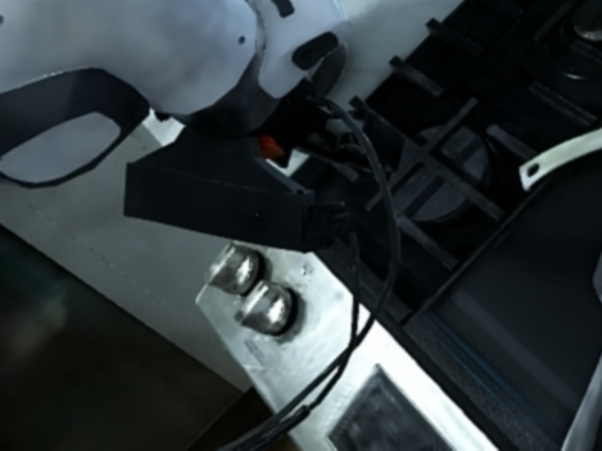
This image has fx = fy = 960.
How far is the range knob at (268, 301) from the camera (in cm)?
88.8
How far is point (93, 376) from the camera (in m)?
1.695
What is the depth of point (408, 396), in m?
0.811
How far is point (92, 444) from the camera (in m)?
1.766
